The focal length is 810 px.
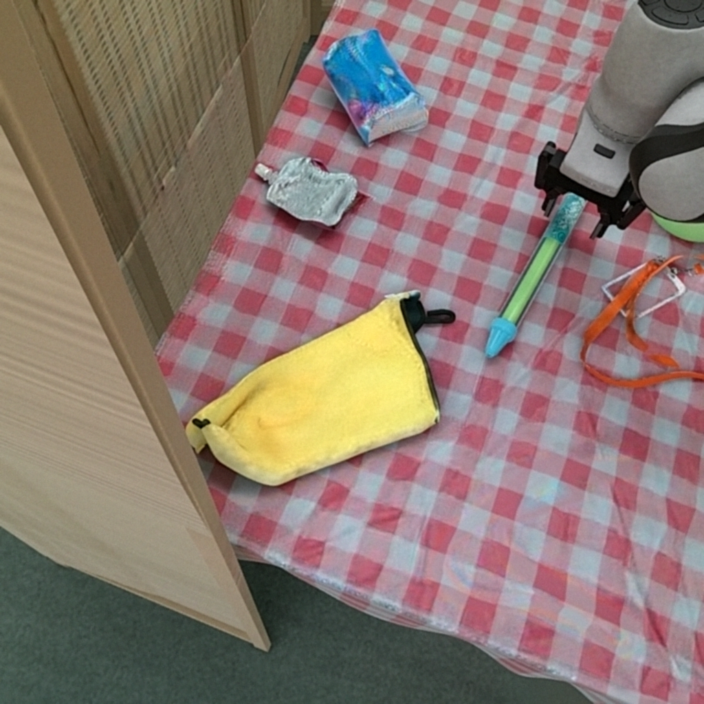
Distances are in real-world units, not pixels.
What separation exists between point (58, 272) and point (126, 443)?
0.208 m

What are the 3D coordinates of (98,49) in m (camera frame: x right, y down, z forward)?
(-0.346, -0.413, 1.113)

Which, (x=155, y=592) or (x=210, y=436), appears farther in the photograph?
(x=155, y=592)

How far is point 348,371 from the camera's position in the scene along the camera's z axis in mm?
925

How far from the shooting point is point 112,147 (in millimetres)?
1233

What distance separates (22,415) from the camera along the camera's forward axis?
0.522 m

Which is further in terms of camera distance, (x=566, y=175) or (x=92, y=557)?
(x=92, y=557)

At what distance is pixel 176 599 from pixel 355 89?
89.1cm

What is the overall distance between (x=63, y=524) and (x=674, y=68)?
0.856m

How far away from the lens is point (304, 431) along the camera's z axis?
35.13 inches

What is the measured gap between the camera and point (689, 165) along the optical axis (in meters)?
0.690

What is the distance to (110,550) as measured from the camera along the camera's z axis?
3.686 ft

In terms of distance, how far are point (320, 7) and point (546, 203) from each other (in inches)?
52.65

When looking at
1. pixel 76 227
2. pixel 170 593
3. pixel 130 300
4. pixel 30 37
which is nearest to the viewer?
pixel 76 227

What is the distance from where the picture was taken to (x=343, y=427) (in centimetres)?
89.0

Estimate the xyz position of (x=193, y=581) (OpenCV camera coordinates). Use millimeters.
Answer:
(-211, 307, 1086)

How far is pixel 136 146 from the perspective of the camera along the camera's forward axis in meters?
1.302

